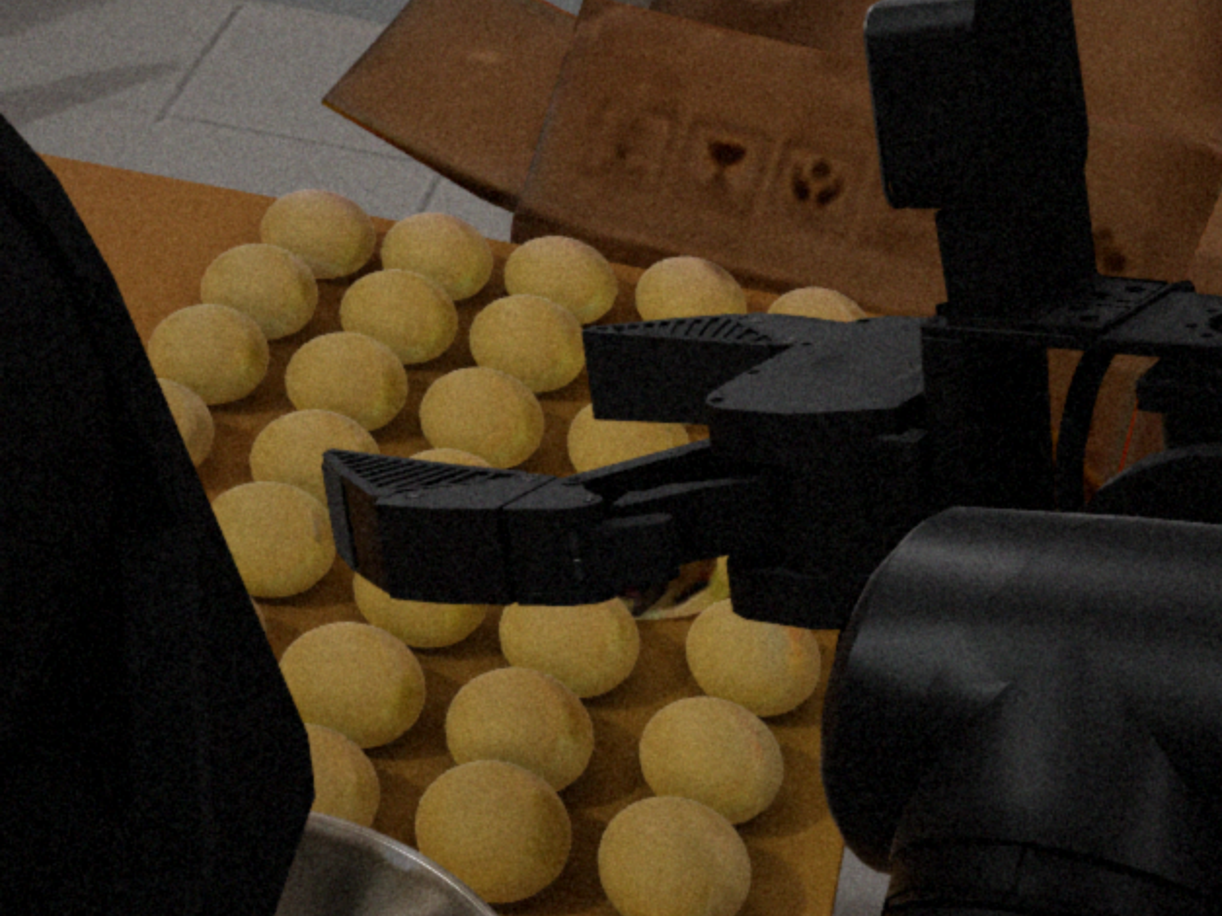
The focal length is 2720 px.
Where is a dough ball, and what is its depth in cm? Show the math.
Location: (359, 388)
Edge pixels: (290, 361), (406, 394)
Apparent size = √((406 - 290)² + (394 - 361)²) = 121 px
Real size ≈ 4.8 cm
Depth = focal length · real size / apparent size = 2720 · 4.8 / 121 = 107.9 cm
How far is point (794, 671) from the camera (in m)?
0.97
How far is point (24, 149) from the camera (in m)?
0.28
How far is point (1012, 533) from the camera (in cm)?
52.9
